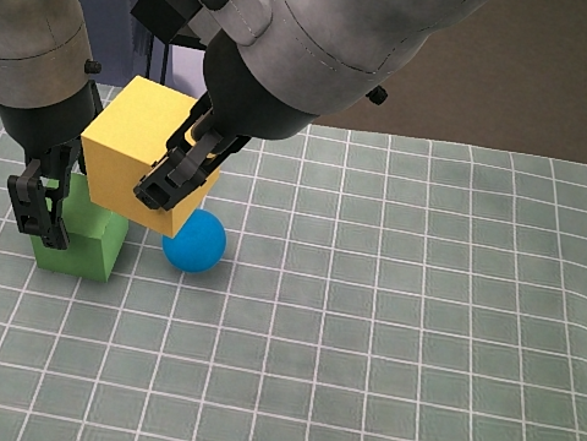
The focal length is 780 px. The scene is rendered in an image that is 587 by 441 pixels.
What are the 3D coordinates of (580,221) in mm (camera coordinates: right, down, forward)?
(318, 1, 878)

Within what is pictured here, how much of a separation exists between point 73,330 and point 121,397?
8.4 centimetres

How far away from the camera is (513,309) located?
2.596 ft

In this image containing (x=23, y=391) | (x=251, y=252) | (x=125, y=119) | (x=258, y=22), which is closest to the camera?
(x=258, y=22)

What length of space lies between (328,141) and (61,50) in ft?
1.354

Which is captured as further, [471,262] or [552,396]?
[471,262]

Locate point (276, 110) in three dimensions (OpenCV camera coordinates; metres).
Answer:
(-0.009, -0.059, 0.423)

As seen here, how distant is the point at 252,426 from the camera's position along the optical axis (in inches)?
26.78

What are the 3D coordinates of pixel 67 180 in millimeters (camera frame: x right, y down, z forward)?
(-191, -34, 655)

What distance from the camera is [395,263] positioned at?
2.659ft

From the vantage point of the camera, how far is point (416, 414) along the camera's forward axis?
707 millimetres

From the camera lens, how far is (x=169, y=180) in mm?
460

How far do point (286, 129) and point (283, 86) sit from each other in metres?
0.049

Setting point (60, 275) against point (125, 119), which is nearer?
point (125, 119)

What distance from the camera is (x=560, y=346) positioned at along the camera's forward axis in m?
0.770

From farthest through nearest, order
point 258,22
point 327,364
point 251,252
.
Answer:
point 251,252, point 327,364, point 258,22

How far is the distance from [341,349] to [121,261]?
23.4 centimetres

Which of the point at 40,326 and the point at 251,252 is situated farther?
the point at 251,252

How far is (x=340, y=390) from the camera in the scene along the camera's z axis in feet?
2.338

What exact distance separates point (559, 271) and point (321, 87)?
0.525m

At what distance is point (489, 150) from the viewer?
36.95 inches

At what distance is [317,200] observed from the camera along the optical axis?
854mm

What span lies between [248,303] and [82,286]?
6.39 inches
